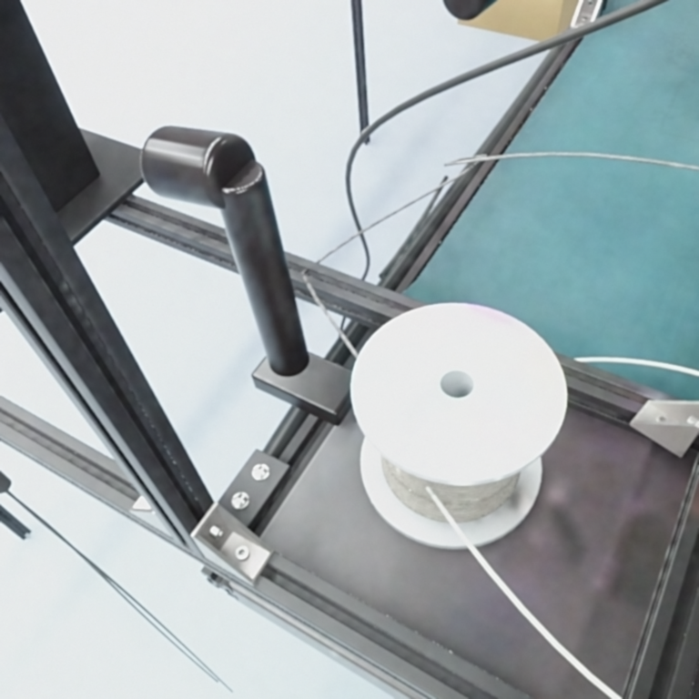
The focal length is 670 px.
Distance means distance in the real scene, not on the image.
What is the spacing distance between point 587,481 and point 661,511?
38 mm

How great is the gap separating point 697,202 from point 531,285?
146 millimetres

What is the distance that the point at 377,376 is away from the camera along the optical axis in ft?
1.04

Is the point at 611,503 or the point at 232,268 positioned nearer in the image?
the point at 611,503

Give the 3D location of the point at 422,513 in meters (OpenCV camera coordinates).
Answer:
(0.038, 0.085, 0.348)

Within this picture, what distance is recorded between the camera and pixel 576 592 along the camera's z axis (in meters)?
0.33

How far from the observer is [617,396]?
36.8 centimetres

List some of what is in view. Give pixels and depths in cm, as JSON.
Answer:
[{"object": "wire", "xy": [474, 158], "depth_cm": 47.8}, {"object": "reel", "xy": [457, 366], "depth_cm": 31.8}]

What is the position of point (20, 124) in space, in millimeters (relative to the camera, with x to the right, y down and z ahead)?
(-211, -144, 433)

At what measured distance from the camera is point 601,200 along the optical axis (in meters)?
0.49

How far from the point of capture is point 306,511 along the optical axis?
1.193 feet

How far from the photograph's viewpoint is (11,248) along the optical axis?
6.60 inches

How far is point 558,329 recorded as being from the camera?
0.42 meters

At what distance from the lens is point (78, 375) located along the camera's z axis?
0.676ft

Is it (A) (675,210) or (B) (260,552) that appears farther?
(A) (675,210)

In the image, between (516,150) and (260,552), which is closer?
(260,552)

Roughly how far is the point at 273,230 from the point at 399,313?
0.12 m

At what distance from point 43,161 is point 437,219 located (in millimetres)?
279
